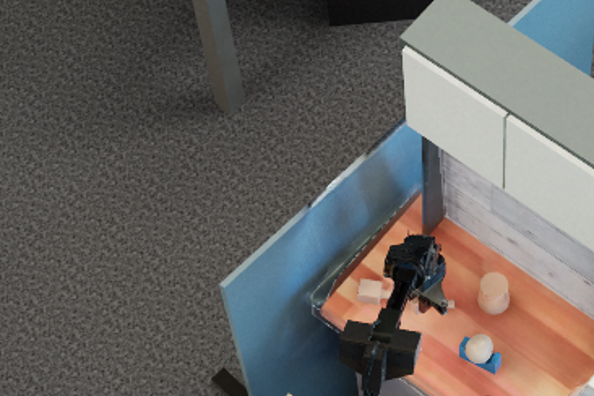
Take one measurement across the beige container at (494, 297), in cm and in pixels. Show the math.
Real size ≈ 6.4 cm
Opposite edges: (494, 272), (494, 314)
Apparent size = 314 - 272 = 42 px
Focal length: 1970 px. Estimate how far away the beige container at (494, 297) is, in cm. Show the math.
Depth = focal length × real size / apparent size = 1970 × 6.4 / 42 = 300.2 cm
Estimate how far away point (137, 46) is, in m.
3.793
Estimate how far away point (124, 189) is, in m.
3.639
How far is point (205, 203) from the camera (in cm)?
361.2
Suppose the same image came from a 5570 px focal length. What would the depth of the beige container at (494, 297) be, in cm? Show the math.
Depth = focal length × real size / apparent size = 5570 × 6.4 / 42 = 848.8 cm
